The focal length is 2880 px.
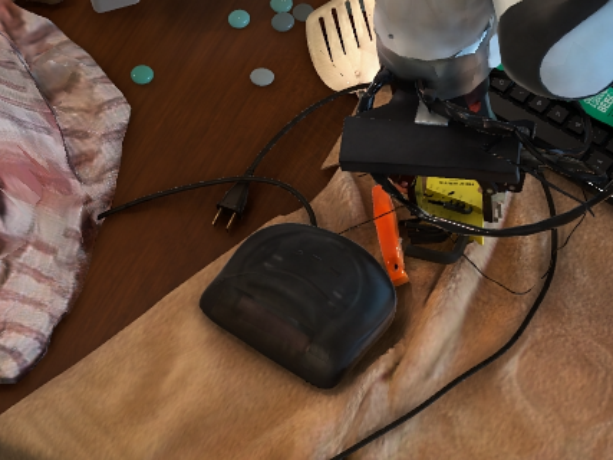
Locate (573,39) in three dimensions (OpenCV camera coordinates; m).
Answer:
(0.185, -0.131, 1.988)

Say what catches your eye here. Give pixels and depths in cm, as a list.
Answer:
- black power cord (237, 190): 233.4 cm

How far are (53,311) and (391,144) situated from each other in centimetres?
33.2

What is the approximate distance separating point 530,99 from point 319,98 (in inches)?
7.09

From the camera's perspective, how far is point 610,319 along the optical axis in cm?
224.9

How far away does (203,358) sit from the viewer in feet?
7.356

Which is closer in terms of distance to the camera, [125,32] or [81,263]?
[81,263]

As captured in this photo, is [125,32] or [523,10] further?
[125,32]

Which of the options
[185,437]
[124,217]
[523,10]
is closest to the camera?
[523,10]

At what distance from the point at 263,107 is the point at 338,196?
0.463 ft

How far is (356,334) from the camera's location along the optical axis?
220.2 centimetres

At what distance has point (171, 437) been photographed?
219.4cm

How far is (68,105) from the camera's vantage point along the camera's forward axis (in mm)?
2411

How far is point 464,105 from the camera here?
2134mm

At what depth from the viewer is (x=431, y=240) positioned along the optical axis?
226.8 centimetres

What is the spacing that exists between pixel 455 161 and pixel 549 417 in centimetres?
22.6

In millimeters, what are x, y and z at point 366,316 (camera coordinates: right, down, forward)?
(46, 67, 2211)

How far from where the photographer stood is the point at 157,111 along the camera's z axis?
7.923 feet
